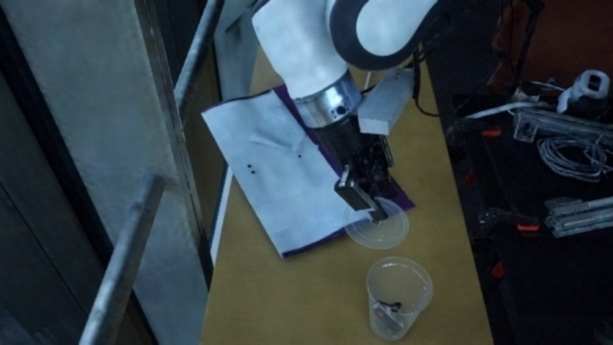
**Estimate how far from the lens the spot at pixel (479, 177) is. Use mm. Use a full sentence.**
The range from the camera to the spot at pixel (479, 177) is 1003 millimetres.

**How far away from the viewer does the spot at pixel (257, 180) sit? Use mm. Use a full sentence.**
The spot at pixel (257, 180) appears at a camera distance of 985 millimetres.

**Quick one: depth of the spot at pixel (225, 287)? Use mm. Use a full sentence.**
The distance between the lens and the spot at pixel (225, 287) is 818 millimetres.

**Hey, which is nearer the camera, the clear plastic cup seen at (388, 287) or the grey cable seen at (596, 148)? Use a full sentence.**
Comparing the clear plastic cup seen at (388, 287) and the grey cable seen at (596, 148), the smaller distance from the camera belongs to the clear plastic cup.

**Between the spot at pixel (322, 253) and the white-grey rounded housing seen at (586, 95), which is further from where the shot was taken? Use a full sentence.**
In terms of distance to the camera, between the white-grey rounded housing seen at (586, 95) and the spot at pixel (322, 253) the larger belongs to the white-grey rounded housing seen at (586, 95).

